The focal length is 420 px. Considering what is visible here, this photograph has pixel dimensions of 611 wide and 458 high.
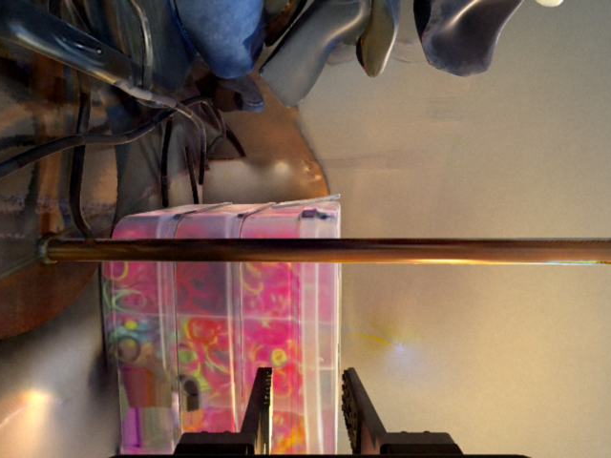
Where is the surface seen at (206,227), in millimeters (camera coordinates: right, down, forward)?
(-59, -1, 244)

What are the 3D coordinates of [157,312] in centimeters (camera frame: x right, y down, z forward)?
(-9.0, 5.0, 24.6)

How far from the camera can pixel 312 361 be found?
238mm

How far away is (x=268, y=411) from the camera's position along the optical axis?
17.0cm

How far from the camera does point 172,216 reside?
255 mm

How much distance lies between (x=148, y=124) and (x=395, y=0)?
17.9 centimetres

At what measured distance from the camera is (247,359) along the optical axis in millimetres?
245

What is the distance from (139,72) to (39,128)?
52 millimetres

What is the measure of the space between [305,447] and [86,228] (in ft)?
0.57

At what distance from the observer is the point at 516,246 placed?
0.17 meters

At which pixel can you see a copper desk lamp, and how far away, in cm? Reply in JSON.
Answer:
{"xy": [24, 257], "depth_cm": 17.2}

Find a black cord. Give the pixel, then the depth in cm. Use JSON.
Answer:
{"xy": [19, 160], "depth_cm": 15.0}

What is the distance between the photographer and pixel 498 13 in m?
0.27

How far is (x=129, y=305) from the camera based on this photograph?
0.25 meters

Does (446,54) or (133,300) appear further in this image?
(446,54)

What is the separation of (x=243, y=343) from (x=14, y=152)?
152 millimetres

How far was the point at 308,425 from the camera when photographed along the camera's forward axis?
0.24m

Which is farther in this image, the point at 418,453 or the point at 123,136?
the point at 123,136

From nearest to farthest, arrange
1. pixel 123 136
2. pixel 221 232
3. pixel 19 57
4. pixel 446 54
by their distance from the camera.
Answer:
pixel 19 57
pixel 123 136
pixel 221 232
pixel 446 54
